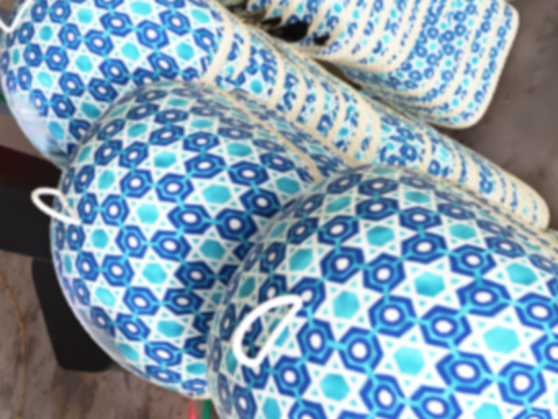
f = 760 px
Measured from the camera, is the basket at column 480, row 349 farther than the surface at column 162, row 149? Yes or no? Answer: no
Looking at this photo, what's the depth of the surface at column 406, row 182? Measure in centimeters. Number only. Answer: 44.9
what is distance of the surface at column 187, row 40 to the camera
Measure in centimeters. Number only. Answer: 68.0
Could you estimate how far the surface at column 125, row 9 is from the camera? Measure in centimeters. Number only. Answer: 66.5
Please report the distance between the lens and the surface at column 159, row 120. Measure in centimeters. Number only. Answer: 56.2
